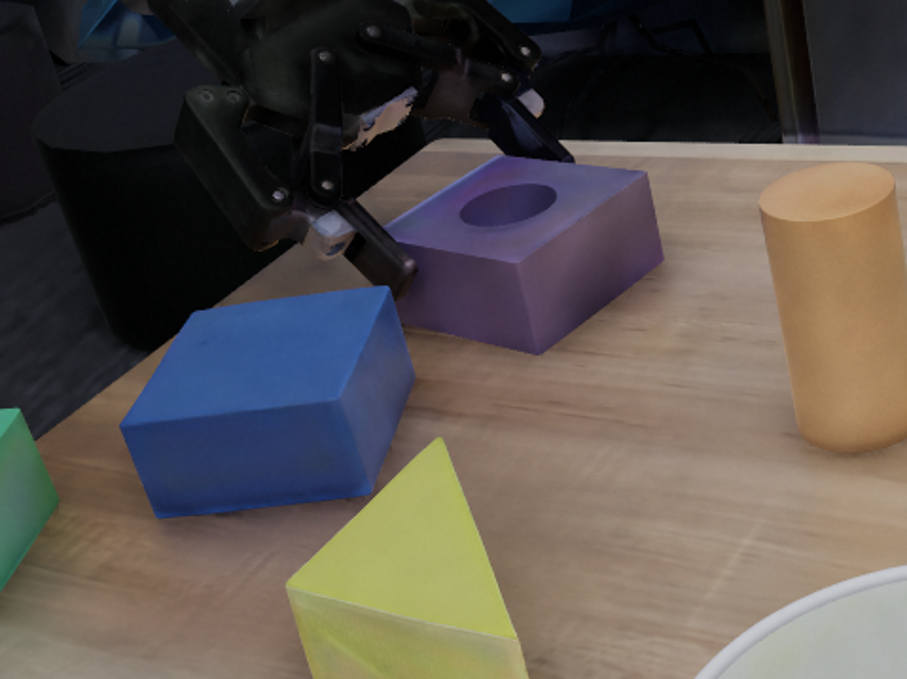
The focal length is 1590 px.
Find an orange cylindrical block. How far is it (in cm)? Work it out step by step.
Location: (809, 210)
Opposite edges: (822, 164), (870, 451)
Span in the image = sqrt((870 - 822)^2 + (451 - 164)^2) = 291 px
Physical span ≈ 8.5 cm
Distance = focal length * physical span / span in the image = 1590 * 8.5 / 291 = 46.4 cm
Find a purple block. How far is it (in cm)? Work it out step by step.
Location: (519, 237)
Opposite edges: (395, 241), (653, 270)
Span in the image = sqrt((653 - 395)^2 + (270 - 241)^2) = 260 px
Physical span ≈ 9.7 cm
Distance = focal length * physical span / span in the image = 1590 * 9.7 / 260 = 59.3 cm
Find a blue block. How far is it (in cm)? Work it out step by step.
Location: (273, 364)
Opposite edges: (121, 422), (412, 385)
Span in the image = sqrt((412 - 121)^2 + (422 - 385)^2) = 293 px
Physical span ≈ 10.1 cm
Distance = focal length * physical span / span in the image = 1590 * 10.1 / 293 = 54.8 cm
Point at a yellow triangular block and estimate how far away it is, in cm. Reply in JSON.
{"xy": [409, 568], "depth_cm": 40.0}
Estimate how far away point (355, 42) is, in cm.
62.3
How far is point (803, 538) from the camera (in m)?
0.44
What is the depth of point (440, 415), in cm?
54.4
